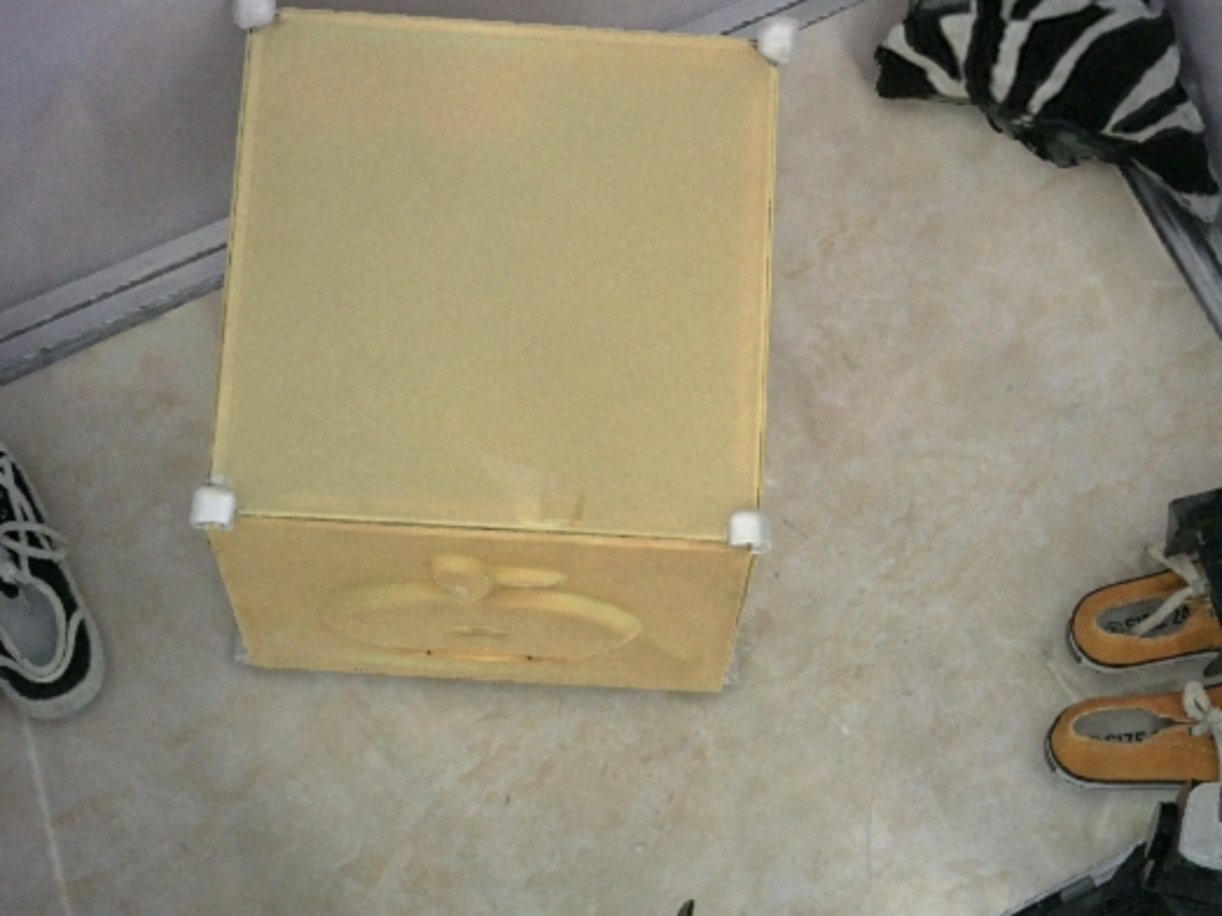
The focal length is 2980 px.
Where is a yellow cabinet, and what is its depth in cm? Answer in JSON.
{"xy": [494, 211], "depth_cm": 196.3}
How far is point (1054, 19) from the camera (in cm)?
230.7
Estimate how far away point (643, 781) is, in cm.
221.1
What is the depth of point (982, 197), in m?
2.385
